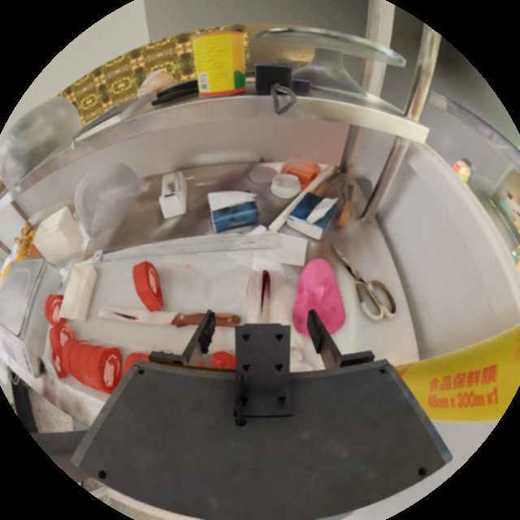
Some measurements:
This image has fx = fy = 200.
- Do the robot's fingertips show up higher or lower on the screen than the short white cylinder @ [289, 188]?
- The robot's fingertips are lower in the image.
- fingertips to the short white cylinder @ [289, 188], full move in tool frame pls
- The hand-frame displacement from the fingertips to the short white cylinder @ [289, 188] is 3.0 inches right, 6.4 inches up and 13.9 inches forward.
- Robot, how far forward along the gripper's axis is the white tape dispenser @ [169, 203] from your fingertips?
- For the fingertips to be even with the white tape dispenser, the arm must advance 12.1 inches.
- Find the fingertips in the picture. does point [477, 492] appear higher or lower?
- Point [477, 492] is lower in the picture.
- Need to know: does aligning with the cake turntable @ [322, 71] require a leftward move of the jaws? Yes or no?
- no
